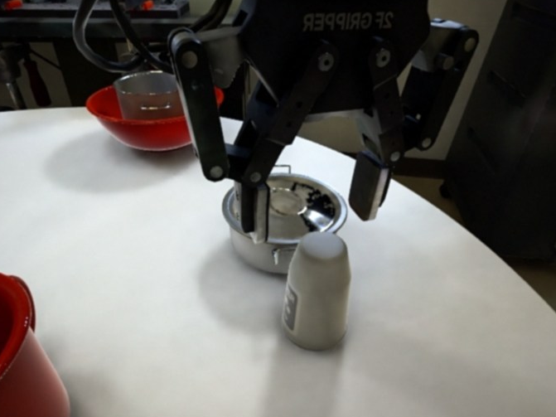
Out of pixel (x=70, y=133) and pixel (x=148, y=376), closest to the camera is pixel (x=148, y=376).
The z-distance from the camera to the grey container @ (x=324, y=297) is 21 cm.
The depth of pixel (x=172, y=228) is 33 cm.
From where the picture was taken, pixel (x=537, y=10) is about 113 cm away.
The Euclidean distance from the grey container @ (x=324, y=297) to pixel (x=148, y=376) measures 11 cm.
The depth of pixel (x=270, y=229) is 28 cm.
The picture puts pixel (x=331, y=396) at a depth of 21 cm.
